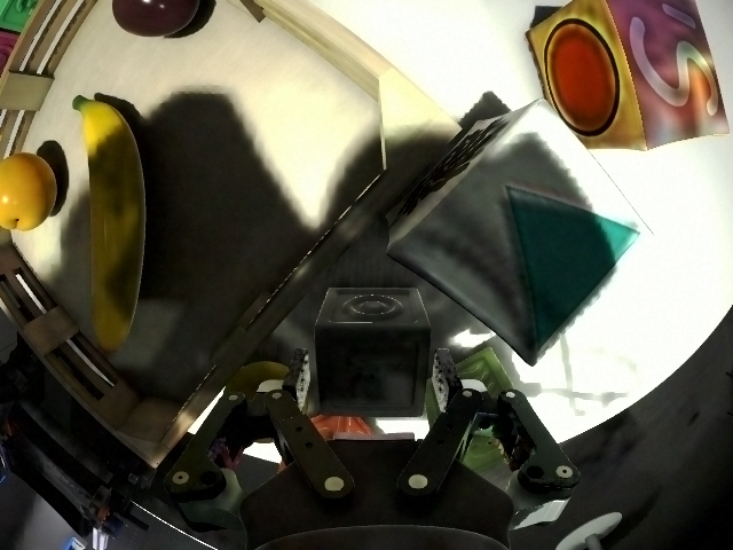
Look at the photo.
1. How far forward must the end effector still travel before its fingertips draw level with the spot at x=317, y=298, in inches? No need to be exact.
about 1 inch
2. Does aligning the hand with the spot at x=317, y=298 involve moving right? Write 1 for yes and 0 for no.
0
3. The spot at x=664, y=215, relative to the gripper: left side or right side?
right
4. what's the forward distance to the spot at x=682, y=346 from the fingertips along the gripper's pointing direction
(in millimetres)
about 20 millimetres
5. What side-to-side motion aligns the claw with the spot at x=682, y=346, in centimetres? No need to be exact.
right by 29 centimetres
